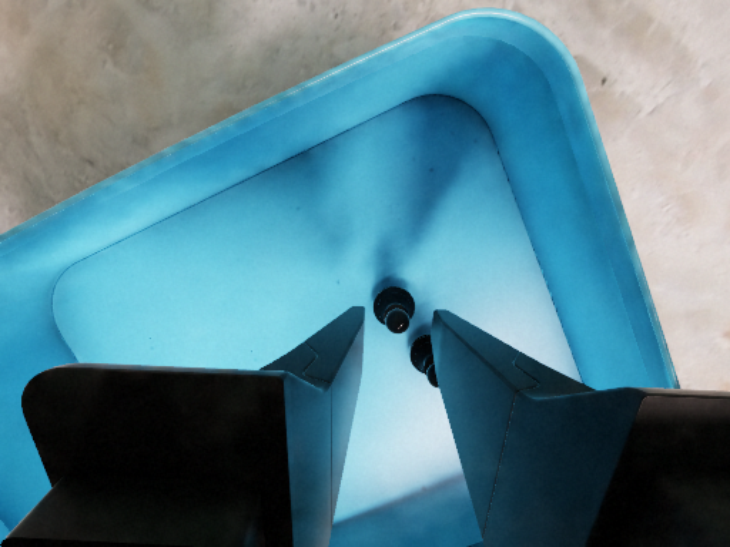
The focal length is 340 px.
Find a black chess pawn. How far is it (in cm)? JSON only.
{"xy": [397, 318], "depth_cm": 11.0}
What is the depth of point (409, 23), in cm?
11.9
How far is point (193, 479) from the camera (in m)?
0.040
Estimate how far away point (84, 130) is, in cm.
12.8
